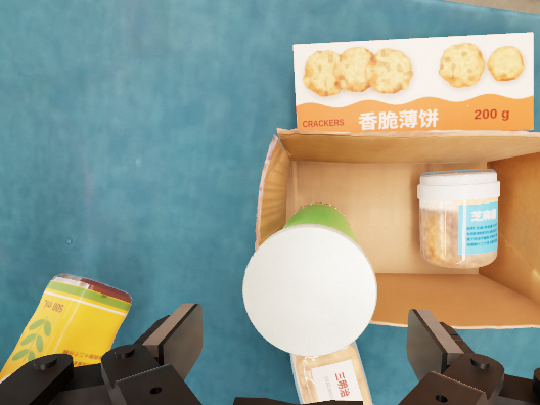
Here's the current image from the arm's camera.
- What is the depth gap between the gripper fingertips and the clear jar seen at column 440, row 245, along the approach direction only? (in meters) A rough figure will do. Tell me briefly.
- About 0.18 m, forward only.
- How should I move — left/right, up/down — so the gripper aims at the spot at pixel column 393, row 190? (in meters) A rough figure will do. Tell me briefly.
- Correction is 0.09 m right and 0.04 m up.
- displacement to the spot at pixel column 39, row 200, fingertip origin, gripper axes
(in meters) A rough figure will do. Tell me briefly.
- 0.32 m left, 0.03 m up and 0.26 m forward, relative to the hand.
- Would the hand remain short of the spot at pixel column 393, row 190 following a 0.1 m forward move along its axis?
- Yes
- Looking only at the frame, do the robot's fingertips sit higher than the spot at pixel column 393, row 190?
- No.
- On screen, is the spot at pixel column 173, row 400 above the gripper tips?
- No.
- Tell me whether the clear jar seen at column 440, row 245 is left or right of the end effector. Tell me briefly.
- From what I can see, right.
